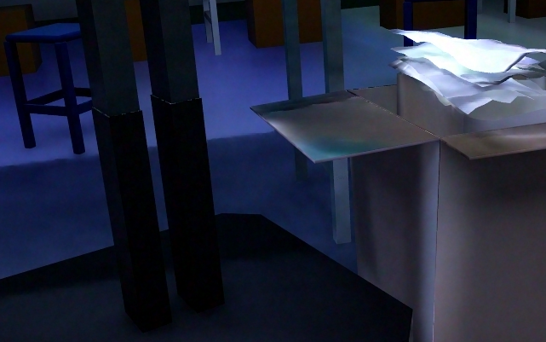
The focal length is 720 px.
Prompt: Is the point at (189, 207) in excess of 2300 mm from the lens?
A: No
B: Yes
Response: A

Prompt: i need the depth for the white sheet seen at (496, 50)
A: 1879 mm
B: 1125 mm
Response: B

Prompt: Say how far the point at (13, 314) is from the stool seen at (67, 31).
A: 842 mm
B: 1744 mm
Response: B

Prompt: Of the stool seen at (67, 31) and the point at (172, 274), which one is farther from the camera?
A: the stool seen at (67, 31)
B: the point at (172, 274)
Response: A

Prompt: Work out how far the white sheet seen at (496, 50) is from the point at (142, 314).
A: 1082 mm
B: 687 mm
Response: B

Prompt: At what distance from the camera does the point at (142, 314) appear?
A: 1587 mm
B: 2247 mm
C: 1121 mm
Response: C

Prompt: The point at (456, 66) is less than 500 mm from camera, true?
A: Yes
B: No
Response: B

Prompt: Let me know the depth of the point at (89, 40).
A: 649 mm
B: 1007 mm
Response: B

